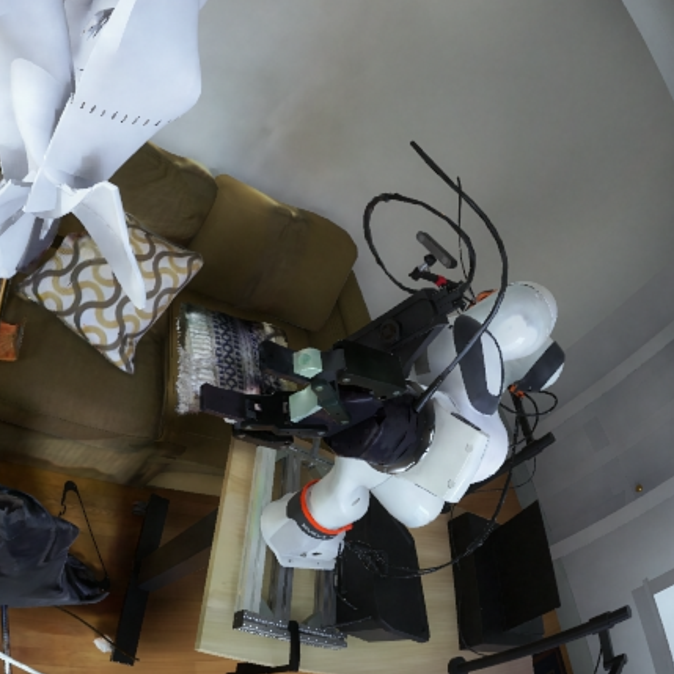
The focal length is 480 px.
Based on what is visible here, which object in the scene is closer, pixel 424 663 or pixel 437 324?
pixel 437 324

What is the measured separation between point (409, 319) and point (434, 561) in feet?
3.840

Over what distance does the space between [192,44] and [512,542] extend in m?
1.534

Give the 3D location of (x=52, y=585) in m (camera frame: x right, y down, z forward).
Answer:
(-0.659, 0.611, 0.912)

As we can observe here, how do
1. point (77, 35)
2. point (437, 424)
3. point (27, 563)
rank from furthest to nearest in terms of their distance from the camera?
1. point (27, 563)
2. point (437, 424)
3. point (77, 35)

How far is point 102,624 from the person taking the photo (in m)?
1.223

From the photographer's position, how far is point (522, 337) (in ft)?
2.143

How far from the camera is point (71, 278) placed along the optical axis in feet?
4.088

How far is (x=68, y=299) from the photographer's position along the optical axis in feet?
4.048

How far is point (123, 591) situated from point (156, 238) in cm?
118.8

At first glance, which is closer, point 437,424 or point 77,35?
point 77,35

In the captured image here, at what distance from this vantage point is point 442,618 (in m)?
1.213

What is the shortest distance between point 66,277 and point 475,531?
1466 millimetres

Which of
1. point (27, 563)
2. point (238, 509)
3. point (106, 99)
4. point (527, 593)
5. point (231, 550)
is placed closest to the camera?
point (106, 99)

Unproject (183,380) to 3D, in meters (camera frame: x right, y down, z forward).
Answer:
(-0.445, 0.130, 1.351)

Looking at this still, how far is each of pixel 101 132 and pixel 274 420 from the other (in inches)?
11.39

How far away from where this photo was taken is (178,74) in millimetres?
91

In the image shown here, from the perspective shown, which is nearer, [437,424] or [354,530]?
[437,424]

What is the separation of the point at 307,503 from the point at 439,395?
1.938ft

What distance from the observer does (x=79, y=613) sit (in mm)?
1193

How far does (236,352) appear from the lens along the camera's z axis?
5.030ft

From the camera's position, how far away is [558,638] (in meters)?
0.936

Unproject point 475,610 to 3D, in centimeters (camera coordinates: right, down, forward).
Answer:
(42.0, 78.4, 121.5)
